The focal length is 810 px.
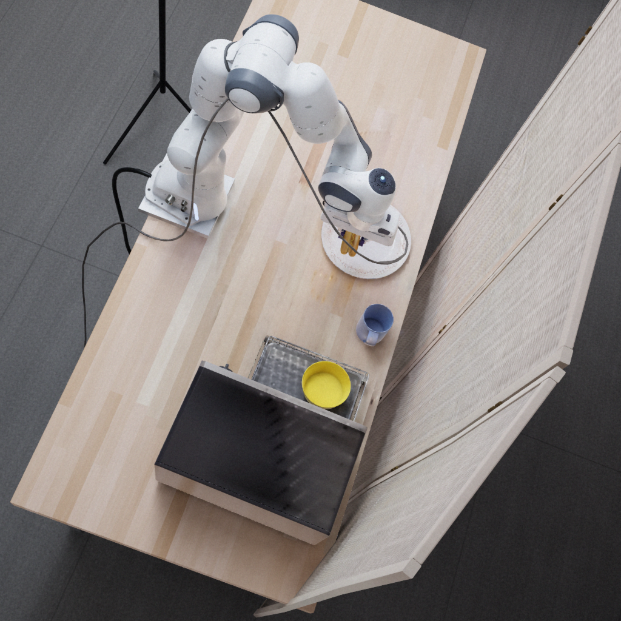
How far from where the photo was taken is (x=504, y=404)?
49.59 inches

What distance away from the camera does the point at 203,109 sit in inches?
69.81

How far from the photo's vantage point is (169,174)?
2.151m

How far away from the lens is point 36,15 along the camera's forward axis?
333.6 centimetres

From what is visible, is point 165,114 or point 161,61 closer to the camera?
point 161,61

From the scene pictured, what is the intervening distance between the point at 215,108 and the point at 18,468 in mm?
1525

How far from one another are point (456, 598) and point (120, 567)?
112.7 centimetres

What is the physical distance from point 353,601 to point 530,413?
71.49 inches

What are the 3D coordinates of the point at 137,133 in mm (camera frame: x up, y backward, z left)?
(704, -3207, 687)

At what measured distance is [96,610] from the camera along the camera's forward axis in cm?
254.4

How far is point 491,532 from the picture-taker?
111.96 inches

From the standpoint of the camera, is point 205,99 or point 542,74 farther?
point 542,74

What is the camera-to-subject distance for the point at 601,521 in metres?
2.926

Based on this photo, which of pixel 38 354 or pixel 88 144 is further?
pixel 88 144

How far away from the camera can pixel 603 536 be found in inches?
114.41

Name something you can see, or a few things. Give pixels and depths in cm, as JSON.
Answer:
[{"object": "yellow bowl", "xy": [333, 389], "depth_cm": 199.2}, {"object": "blue mug", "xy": [374, 324], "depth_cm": 220.5}, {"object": "black toaster oven", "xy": [267, 436], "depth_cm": 181.7}]

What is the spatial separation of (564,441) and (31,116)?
240.0 cm

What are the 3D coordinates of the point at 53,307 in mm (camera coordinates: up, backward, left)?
(10, -2886, 921)
